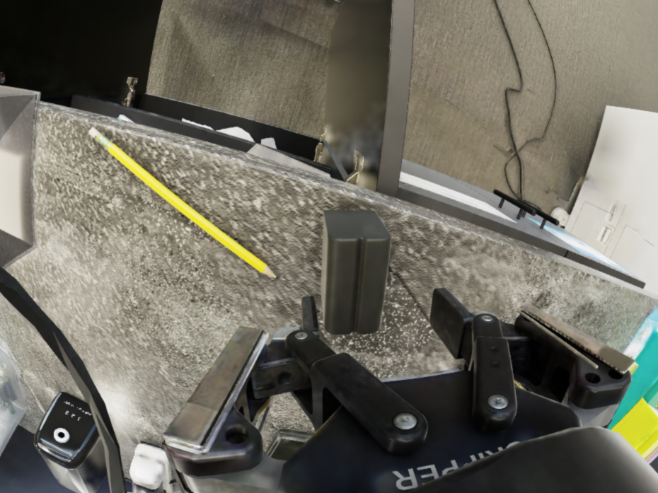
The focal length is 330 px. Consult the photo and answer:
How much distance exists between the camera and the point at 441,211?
1.450ft

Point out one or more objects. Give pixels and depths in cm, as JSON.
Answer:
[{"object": "dark grey block", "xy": [349, 248], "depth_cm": 19.1}, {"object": "yellow pencil", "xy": [183, 209], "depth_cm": 22.4}]

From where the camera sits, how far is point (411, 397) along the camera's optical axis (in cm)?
8.7

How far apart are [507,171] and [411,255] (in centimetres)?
110.5

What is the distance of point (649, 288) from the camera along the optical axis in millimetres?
743

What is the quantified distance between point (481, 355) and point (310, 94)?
1021mm

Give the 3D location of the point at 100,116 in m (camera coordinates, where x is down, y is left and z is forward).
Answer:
(-0.106, 0.192, 0.216)

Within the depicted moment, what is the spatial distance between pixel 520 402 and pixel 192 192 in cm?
23.1

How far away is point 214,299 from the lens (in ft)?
0.876

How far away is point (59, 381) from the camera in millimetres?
315

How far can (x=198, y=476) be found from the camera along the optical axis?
63mm

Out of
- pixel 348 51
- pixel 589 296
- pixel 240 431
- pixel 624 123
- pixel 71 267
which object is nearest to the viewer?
pixel 240 431

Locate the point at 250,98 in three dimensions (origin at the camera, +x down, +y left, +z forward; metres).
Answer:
(-0.469, 0.247, 0.959)

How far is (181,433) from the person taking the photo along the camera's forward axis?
2.53 inches

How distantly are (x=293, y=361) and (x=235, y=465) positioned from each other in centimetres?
5.1

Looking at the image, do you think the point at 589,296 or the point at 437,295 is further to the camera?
the point at 589,296

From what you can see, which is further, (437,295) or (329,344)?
(329,344)

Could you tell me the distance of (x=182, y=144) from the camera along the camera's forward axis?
0.700 feet
